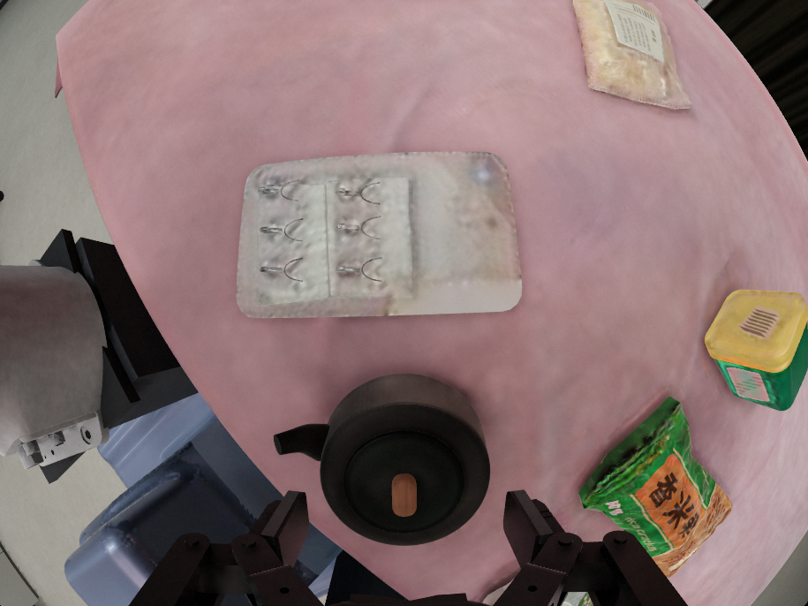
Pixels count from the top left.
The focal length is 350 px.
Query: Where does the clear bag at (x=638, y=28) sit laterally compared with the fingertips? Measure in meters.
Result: right 0.205 meters
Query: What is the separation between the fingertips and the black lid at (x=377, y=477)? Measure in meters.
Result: roughly 0.022 meters
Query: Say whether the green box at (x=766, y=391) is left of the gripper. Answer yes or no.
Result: no
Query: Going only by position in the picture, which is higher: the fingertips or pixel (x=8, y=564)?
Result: the fingertips
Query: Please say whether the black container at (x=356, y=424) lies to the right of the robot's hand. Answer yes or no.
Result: no
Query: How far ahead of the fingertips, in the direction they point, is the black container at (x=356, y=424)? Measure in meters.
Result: roughly 0.023 meters
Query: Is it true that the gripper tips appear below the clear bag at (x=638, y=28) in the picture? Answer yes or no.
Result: yes
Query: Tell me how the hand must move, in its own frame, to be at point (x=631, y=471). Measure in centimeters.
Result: right 15.9 centimeters, down 2.9 centimeters, forward 5.5 centimeters
